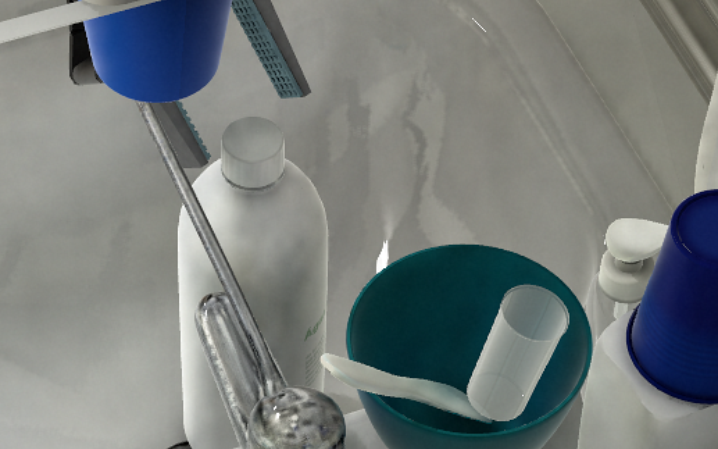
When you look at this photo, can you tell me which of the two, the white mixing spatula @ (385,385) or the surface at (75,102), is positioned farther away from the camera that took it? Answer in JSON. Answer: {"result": "surface at (75,102)"}
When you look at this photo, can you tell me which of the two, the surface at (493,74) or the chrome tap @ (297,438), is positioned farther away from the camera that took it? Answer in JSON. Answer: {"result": "surface at (493,74)"}
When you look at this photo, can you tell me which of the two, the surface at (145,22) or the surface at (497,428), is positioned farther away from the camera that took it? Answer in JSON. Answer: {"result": "surface at (497,428)"}
